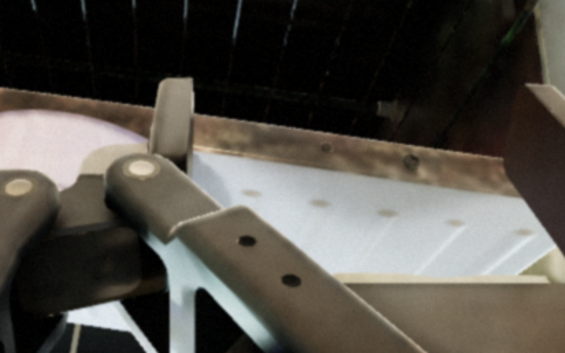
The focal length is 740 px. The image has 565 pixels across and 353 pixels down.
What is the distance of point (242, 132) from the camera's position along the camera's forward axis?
29.1cm

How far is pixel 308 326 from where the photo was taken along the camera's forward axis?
0.082 metres

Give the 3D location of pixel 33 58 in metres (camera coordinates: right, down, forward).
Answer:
(-0.188, -0.089, 0.538)

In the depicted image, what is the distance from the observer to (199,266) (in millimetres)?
95

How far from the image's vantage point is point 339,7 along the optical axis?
48.6 cm

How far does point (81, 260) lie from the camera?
0.376 feet

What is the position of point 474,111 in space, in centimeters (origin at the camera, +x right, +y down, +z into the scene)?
(10.0, -3.5, 40.3)

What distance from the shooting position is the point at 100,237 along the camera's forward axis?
11.4 cm

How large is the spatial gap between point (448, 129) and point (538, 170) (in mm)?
270

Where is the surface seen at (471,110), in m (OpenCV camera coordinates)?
(0.099, -0.037, 0.407)

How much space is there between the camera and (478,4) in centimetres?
41.4

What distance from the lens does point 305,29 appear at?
50.8 cm

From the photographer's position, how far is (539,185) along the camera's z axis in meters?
0.158
